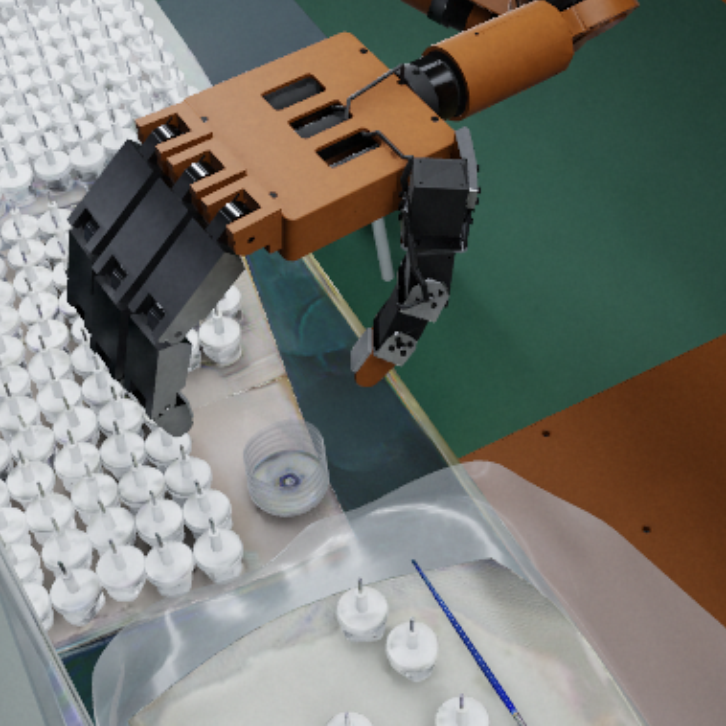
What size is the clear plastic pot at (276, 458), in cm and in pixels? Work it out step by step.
Actual size: about 7.3 cm
Opposite edges: (278, 421), (294, 515)
Size in pixels = sqrt((294 - 278)^2 + (515 - 421)^2) = 95 px
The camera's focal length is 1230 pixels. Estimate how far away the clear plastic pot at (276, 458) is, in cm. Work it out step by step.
Depth = focal length * actual size / size in pixels = 1230 * 7.3 / 95 = 94.5 cm
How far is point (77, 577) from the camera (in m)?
0.883
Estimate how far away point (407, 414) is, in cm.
100.8
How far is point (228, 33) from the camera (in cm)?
190.7
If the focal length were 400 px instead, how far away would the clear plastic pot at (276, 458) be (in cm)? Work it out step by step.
Depth = focal length * actual size / size in pixels = 400 * 7.3 / 95 = 30.7 cm
